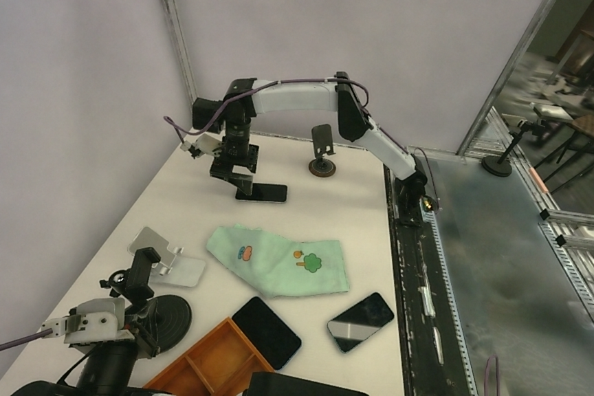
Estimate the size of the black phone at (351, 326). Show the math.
Physical span ≈ 14.7 cm
Edge pixels: (333, 340), (386, 303)
Span in pixels = √((386 - 333)² + (340 - 303)²) = 65 px
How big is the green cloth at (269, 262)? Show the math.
Physical span ≈ 33.0 cm
Edge pixels: (211, 253), (347, 276)
Span in pixels = √((347 - 211)² + (276 - 253)²) = 138 px
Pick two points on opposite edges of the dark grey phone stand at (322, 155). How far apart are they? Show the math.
Physical span ≈ 16.7 cm
Edge pixels: (322, 124), (322, 177)
Span in pixels = 177 - 124 = 53 px
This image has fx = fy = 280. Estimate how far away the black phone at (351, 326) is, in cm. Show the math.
Distance from the camera = focal length · physical span / span in pixels = 280 · 14.7 / 65 = 63.3 cm
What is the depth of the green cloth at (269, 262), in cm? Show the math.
Distance from the camera = focal length · physical span / span in pixels = 280 · 33.0 / 138 = 67.0 cm
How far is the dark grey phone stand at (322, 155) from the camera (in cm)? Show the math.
Distance from the camera = focal length · physical span / span in pixels = 280 · 16.7 / 53 = 88.2 cm
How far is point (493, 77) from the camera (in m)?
0.894
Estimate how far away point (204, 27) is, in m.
0.836
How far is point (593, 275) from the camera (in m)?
0.783
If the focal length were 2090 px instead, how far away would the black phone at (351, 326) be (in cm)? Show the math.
Distance from the camera = focal length · physical span / span in pixels = 2090 · 14.7 / 65 = 472.7 cm
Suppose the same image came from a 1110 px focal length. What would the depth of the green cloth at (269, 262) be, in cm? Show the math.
Distance from the camera = focal length · physical span / span in pixels = 1110 · 33.0 / 138 = 265.4 cm
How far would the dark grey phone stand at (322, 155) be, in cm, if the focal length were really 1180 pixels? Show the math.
Distance from the camera = focal length · physical span / span in pixels = 1180 · 16.7 / 53 = 371.8 cm
